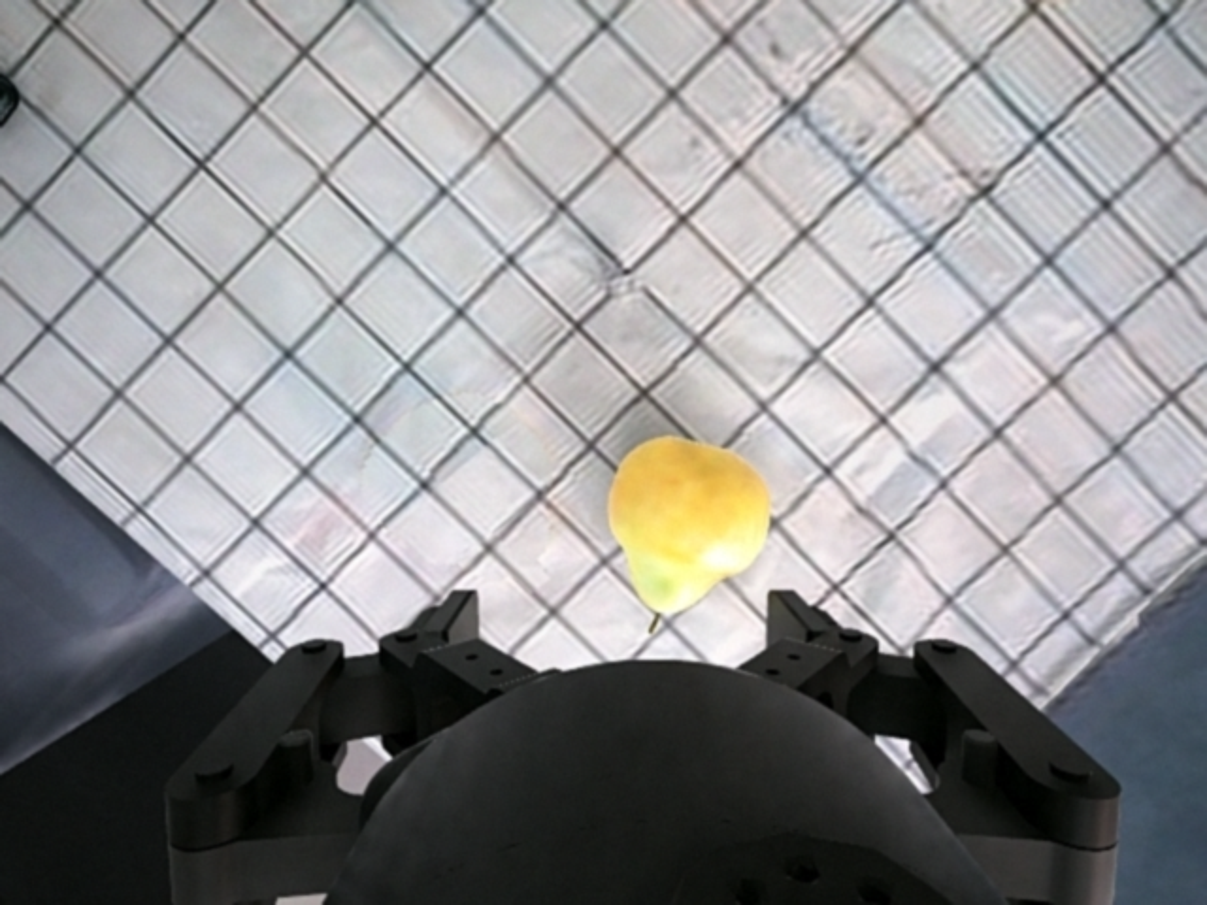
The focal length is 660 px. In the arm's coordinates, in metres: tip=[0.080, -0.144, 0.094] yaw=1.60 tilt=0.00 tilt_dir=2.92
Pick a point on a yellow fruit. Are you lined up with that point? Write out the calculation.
Yellow fruit: pixel (704, 502)
Spot straight below the gripper: (613, 524)
Error right in the picture ≈ 0.037 m
Error up in the picture ≈ 0.023 m
Picture right, in the arm's axes = (cos(yaw), sin(yaw)) = (cos(1.60), sin(1.60)) = (-0.029, 1.000)
Picture up, in the arm's axes = (-sin(yaw), cos(yaw)) = (-1.000, -0.029)
Move = error right · picture right + error up · picture up = 0.037 · (-0.029, 1.000) + 0.023 · (-1.000, -0.029) = (-0.024, 0.036) m
New position = tip + move = (0.080, -0.144) + (-0.024, 0.036) = (0.056, -0.108) m
Length of the move = √((-0.024)² + 0.036²) = 0.043 m
Lined up (within 0.02 m)? 0.043 ≥ 0.02, so no
